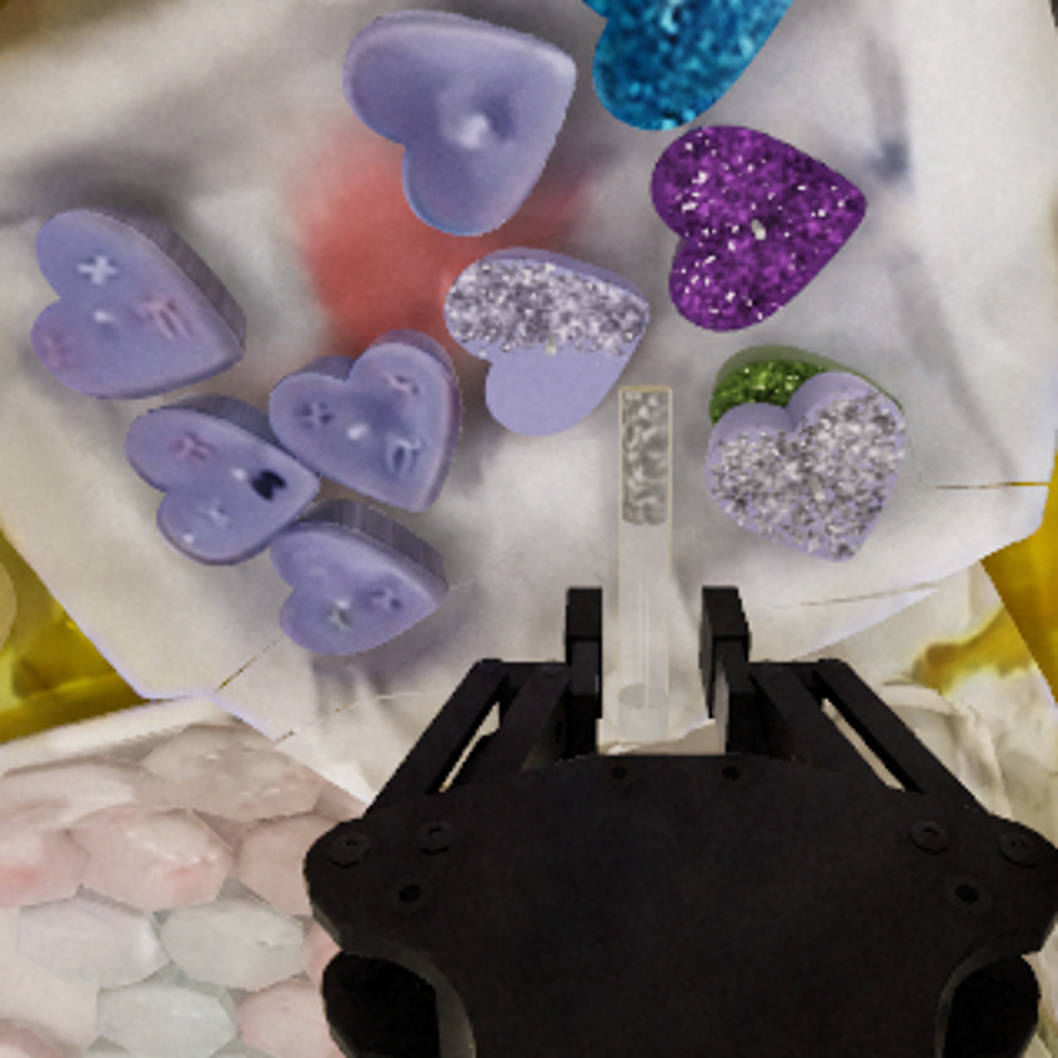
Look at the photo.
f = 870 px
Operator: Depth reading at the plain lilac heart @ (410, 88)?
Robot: 14.4 cm
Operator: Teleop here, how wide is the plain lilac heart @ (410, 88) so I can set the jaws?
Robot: 3.5 cm
